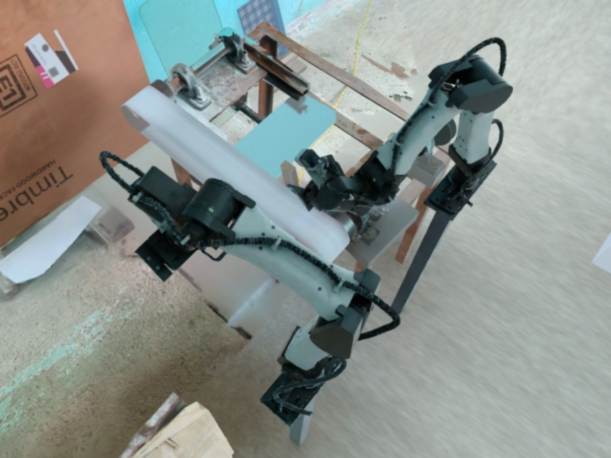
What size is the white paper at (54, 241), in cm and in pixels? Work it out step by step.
Physical size ≈ 47.2 cm
Edges: (8, 278), (99, 205)
Size in pixels = √((99 − 8)² + (278 − 205)²) = 117 px
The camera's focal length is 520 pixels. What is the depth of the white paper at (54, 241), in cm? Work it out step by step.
Depth = focal length × physical size ÷ size in pixels = 520 × 47.2 ÷ 117 = 209.8 cm
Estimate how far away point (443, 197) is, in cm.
127.0
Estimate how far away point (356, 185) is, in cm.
106.5
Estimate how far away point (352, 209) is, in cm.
108.8
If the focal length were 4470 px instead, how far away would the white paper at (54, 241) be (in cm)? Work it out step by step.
Depth = focal length × physical size ÷ size in pixels = 4470 × 47.2 ÷ 117 = 1803.3 cm
